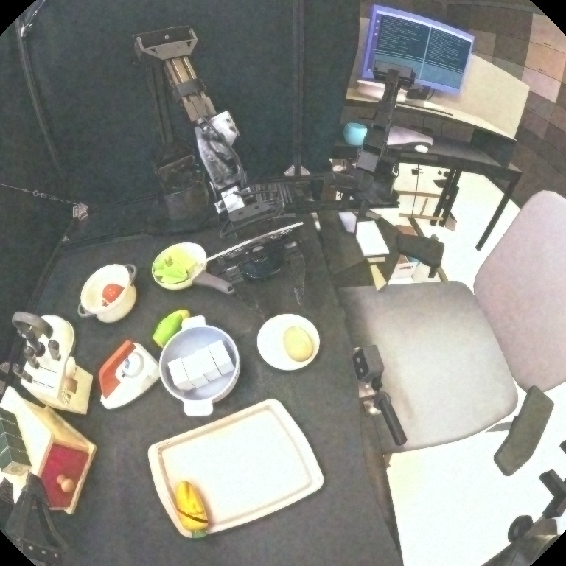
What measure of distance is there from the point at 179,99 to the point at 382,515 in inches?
26.53

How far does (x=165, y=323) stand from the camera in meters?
0.387

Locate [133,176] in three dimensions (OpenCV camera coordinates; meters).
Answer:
(-0.483, -0.343, 0.688)

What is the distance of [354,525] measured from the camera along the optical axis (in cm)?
22.9

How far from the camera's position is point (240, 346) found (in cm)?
41.0

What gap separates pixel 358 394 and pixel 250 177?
2.141ft

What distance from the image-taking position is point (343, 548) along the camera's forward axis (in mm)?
206

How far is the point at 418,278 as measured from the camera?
1468 millimetres

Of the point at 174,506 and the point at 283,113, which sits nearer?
the point at 174,506

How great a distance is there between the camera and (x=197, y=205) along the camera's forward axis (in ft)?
1.926

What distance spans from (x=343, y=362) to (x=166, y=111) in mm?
586

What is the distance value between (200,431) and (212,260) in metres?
0.245

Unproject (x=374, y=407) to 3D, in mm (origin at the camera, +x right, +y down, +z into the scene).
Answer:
(135, 184, 335)

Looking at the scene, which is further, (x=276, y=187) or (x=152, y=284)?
(x=276, y=187)

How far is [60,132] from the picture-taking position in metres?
0.468

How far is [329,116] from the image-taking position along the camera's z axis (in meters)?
0.684

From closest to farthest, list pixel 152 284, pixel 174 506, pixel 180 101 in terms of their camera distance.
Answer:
pixel 174 506 → pixel 180 101 → pixel 152 284
